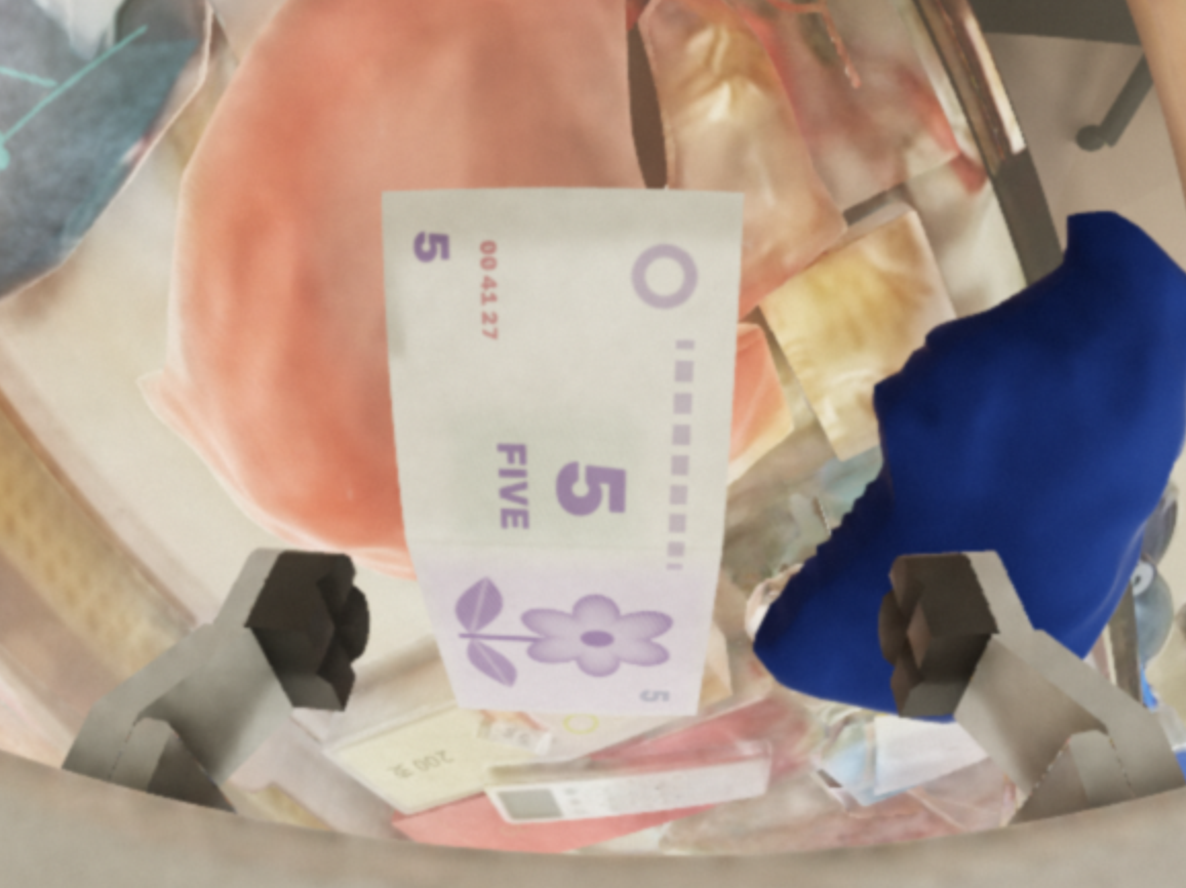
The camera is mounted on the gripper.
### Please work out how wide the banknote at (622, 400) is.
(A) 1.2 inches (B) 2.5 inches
B

